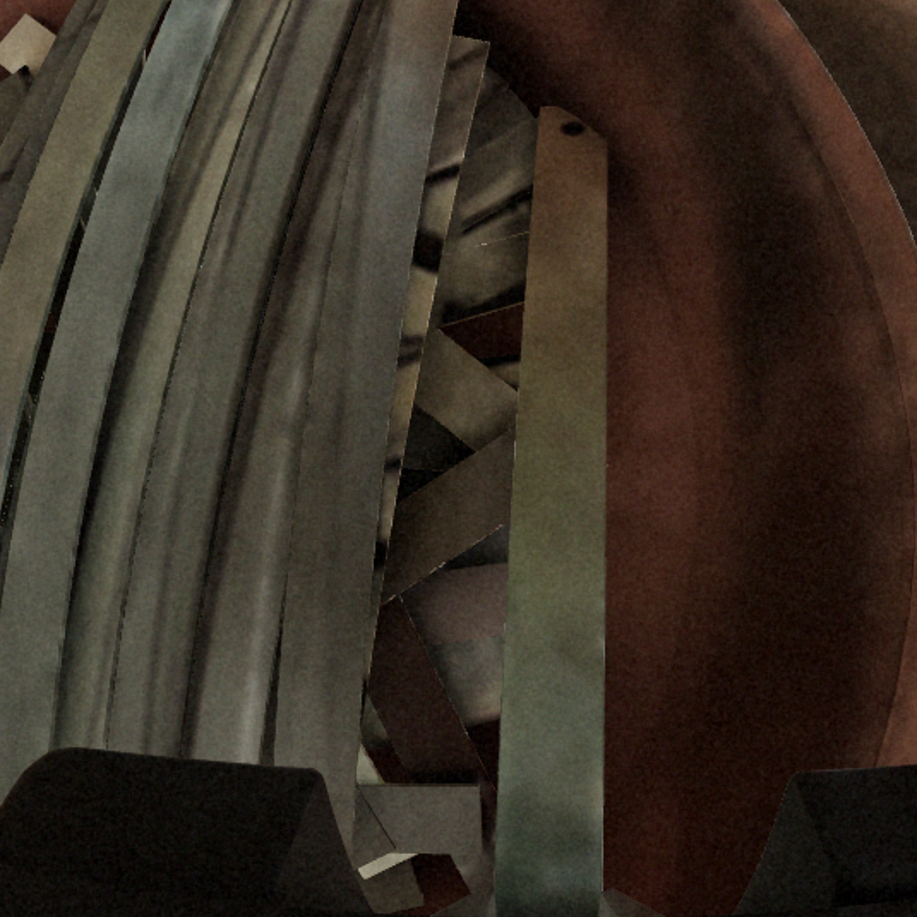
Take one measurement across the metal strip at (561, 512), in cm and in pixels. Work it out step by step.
Actual span ~ 2.0 cm
Opposite edges: (511, 512), (606, 513)
Span in the image = sqrt((606 - 511)**2 + (513 - 512)**2) = 95 px
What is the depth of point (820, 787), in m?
0.048
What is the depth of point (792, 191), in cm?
18.8
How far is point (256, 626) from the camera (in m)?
0.200
